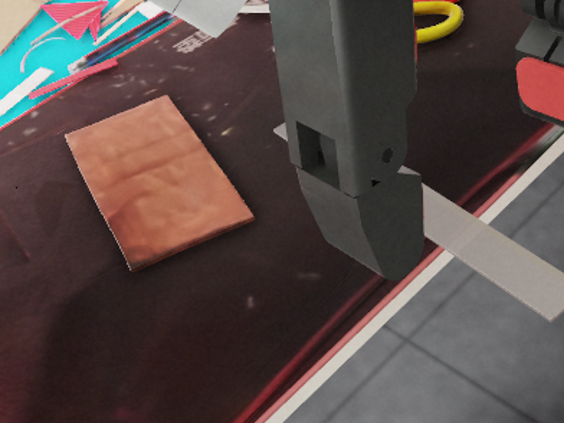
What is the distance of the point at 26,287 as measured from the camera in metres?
0.460

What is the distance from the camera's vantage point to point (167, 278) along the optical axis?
17.76 inches

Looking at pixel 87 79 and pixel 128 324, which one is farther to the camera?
pixel 87 79

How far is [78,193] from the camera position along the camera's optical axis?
20.17 inches

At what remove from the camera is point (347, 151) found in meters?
0.314

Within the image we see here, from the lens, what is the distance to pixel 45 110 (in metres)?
0.581

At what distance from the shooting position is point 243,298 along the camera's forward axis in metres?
0.434

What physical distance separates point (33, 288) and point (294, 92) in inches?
8.26

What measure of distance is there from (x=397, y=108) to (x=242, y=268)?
0.160 metres

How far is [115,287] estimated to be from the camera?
451mm

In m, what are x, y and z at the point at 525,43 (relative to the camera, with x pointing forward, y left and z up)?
(0.411, -0.117, 0.081)

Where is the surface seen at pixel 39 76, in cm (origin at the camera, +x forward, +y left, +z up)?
(61.4, 17.4, 9.7)

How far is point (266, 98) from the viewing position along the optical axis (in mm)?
562

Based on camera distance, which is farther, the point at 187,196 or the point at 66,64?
the point at 66,64

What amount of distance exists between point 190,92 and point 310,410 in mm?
777

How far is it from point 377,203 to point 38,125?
311 mm

